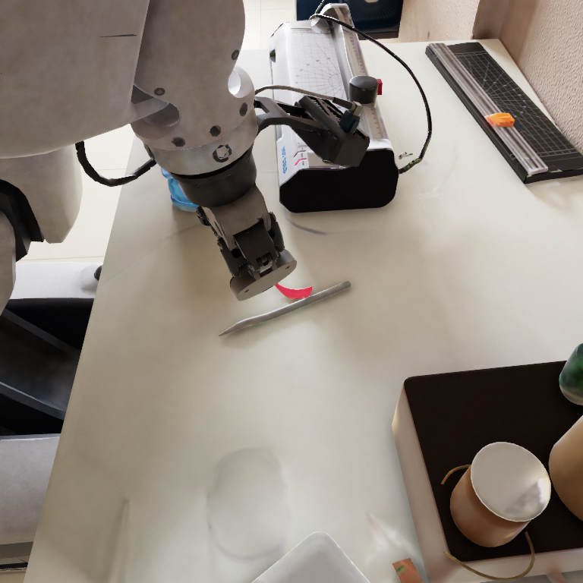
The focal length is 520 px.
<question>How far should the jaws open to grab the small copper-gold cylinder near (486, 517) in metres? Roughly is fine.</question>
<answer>0.05</answer>
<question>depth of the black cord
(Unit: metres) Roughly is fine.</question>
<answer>0.65</answer>
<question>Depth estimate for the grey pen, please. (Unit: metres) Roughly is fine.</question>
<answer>0.53</answer>
